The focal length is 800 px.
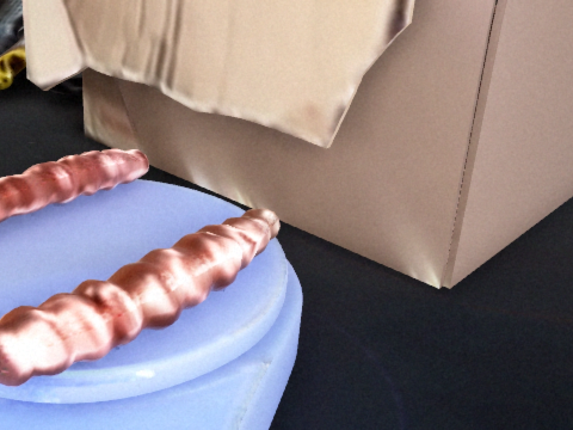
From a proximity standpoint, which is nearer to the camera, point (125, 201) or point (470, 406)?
point (470, 406)

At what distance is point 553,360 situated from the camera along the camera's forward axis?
1.039 ft

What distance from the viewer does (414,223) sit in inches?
13.87

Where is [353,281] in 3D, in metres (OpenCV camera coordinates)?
(0.030, 0.030, 0.358)

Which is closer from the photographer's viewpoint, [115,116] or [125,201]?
[125,201]

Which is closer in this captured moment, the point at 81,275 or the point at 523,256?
the point at 81,275

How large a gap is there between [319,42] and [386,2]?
3.3 cm

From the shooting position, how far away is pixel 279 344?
261mm

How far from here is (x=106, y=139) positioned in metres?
0.471

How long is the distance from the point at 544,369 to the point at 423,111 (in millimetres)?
112

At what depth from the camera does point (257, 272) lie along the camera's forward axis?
0.278 metres

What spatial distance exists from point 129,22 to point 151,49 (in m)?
0.020

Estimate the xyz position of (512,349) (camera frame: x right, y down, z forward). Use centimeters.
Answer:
(9.0, 5.4, 32.1)

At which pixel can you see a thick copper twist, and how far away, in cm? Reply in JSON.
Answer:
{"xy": [111, 305], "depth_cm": 22.0}

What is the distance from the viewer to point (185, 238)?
0.255 m

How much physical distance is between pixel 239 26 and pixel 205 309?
0.137m

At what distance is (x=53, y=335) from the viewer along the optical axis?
0.208m

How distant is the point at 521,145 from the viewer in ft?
1.212
